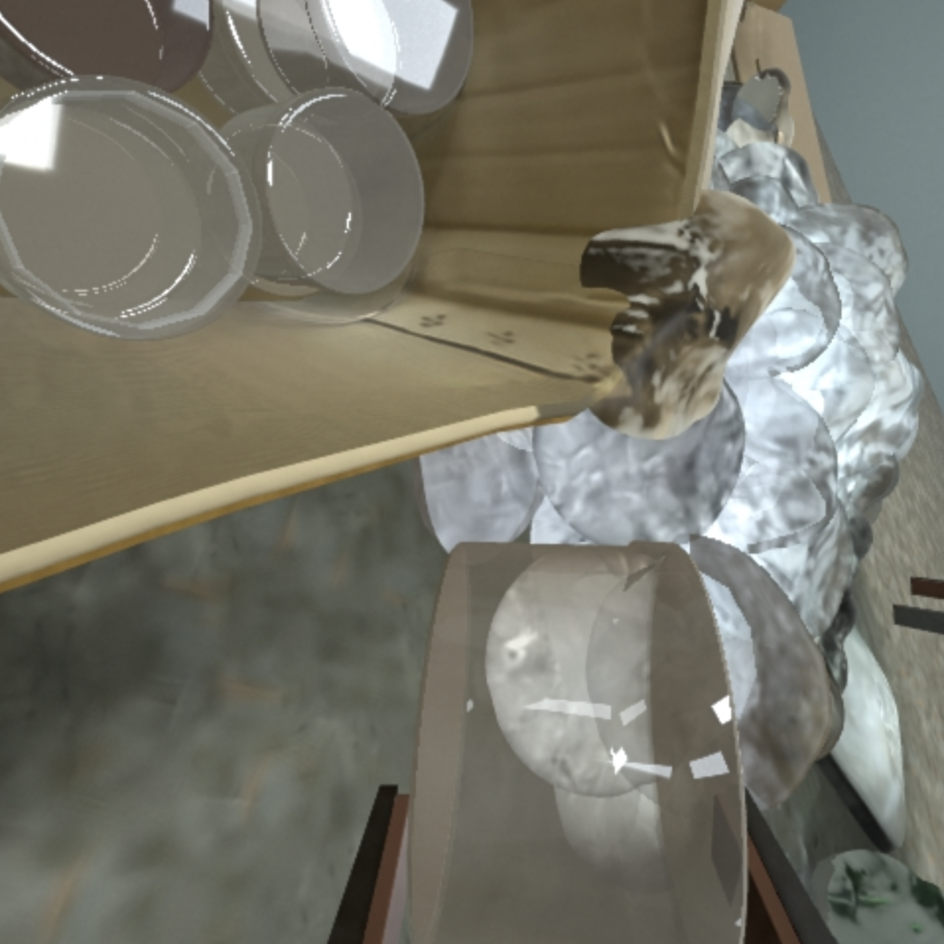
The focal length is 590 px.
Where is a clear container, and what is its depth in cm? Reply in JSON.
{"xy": [590, 736], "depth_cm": 11.1}
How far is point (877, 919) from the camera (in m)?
0.369
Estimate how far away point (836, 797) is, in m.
0.706
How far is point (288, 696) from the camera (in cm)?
32.7
